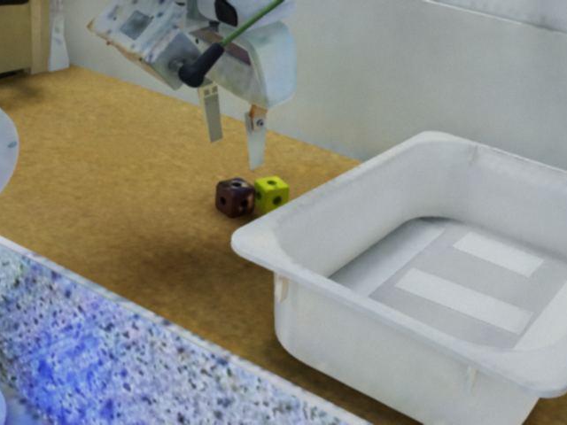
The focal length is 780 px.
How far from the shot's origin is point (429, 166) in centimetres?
93.8

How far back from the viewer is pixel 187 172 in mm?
1017

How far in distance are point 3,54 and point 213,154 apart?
419mm

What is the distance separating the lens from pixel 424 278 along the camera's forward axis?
828mm

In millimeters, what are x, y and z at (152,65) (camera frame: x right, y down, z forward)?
(-112, -127, 671)

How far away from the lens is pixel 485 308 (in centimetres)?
78.7

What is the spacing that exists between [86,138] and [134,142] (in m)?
0.065

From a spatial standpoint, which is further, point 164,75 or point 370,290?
point 370,290

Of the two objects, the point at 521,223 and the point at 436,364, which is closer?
the point at 436,364

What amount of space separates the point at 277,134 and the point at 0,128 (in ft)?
1.988

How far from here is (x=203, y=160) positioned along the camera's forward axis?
105.5 centimetres

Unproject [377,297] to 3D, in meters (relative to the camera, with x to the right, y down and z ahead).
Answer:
(0.095, 0.086, 0.786)

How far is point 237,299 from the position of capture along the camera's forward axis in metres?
0.763

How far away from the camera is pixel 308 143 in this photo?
1148 millimetres

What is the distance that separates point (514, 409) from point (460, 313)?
17.7 cm

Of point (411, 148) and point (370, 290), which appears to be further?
point (411, 148)

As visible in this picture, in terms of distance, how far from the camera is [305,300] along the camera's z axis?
2.111 ft
